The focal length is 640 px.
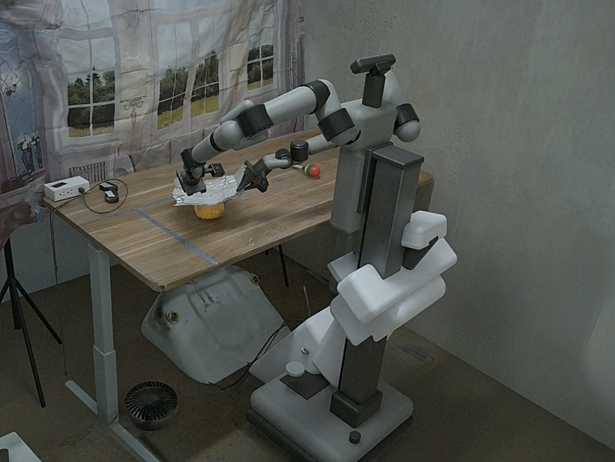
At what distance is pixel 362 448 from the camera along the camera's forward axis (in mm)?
2277

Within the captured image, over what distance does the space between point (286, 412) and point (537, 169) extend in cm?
135.6

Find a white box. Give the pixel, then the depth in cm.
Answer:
(69, 189), 230.1 cm

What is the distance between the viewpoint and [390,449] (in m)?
2.53

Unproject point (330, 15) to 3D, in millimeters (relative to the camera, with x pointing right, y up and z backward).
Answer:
(107, 1023, -3038)

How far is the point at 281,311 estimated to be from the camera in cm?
327.8

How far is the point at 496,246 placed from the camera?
2.77 m

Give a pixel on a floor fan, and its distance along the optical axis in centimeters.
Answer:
[153,406], 248.5 centimeters

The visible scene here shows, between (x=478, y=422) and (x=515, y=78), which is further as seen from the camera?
(x=478, y=422)

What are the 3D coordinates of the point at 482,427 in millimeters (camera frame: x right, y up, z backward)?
(738, -826, -2694)

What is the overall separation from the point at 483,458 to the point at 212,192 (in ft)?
4.89

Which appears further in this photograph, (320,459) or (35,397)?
(35,397)

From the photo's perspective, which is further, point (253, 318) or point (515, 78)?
point (253, 318)

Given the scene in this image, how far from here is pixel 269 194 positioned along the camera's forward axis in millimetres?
2532

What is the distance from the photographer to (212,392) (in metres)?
2.71

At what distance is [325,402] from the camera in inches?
95.76

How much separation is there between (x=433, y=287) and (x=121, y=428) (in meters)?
1.32

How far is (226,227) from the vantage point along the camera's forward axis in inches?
88.70

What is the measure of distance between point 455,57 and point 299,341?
1.33m
